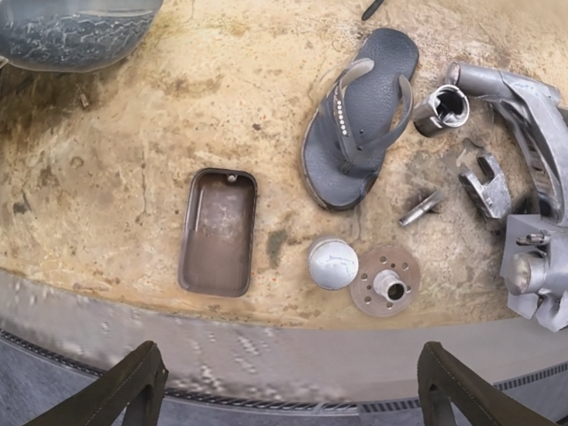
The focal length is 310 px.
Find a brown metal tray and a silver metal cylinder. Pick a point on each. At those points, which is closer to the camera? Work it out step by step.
Brown metal tray: at (208, 222), depth ≈ 40.5 cm
Silver metal cylinder: at (332, 255), depth ≈ 34.4 cm
Depths: 34.4 < 40.5
Answer: silver metal cylinder
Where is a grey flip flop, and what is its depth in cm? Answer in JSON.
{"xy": [345, 163], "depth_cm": 38.0}
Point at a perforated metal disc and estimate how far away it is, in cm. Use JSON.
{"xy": [377, 273], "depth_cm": 40.8}
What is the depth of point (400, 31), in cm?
39.5
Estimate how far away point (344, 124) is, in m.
0.354
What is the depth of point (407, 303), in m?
0.410
